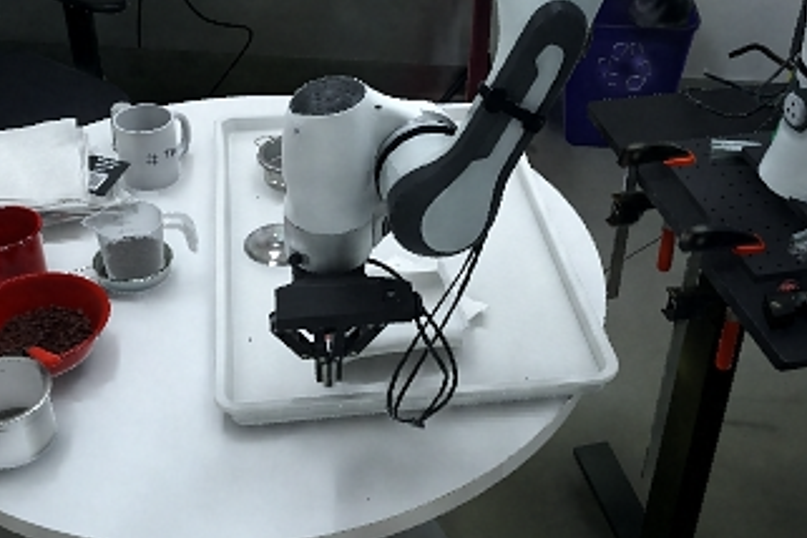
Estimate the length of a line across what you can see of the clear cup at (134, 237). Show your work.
True size ≈ 10.6 cm
Edge pixels: (103, 253), (183, 213)
Size in the image = √((183 - 103)² + (253 - 213)²) = 89 px
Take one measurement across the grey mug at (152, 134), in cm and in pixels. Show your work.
True size ≈ 12.6 cm
Edge pixels: (152, 103), (152, 191)
Size in the image = 191 - 103 = 88 px
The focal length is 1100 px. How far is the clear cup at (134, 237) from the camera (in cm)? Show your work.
Depth = focal length × true size / size in the image = 1100 × 10.6 / 89 = 131.0 cm
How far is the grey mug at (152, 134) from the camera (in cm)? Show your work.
Depth = focal length × true size / size in the image = 1100 × 12.6 / 88 = 157.5 cm
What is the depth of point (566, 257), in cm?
140.9
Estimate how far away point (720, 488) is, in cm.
209.0
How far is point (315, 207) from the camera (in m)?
1.03
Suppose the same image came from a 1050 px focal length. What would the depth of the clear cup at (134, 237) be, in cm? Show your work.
Depth = focal length × true size / size in the image = 1050 × 10.6 / 89 = 125.1 cm
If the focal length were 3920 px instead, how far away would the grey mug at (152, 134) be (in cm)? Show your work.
Depth = focal length × true size / size in the image = 3920 × 12.6 / 88 = 561.3 cm
